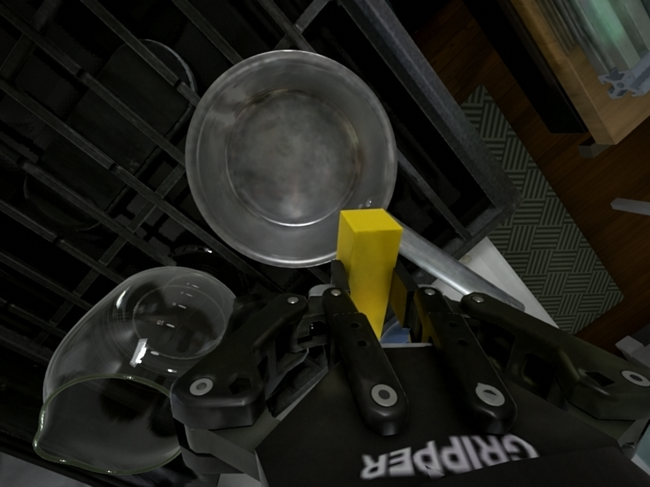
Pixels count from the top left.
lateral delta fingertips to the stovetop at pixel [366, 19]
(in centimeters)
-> Right by 1.9 cm.
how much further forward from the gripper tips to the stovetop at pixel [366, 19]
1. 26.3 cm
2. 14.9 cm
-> 2.
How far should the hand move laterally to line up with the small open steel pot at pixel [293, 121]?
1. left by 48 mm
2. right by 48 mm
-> 1.
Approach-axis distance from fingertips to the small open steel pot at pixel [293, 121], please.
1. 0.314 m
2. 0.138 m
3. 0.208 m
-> 2.
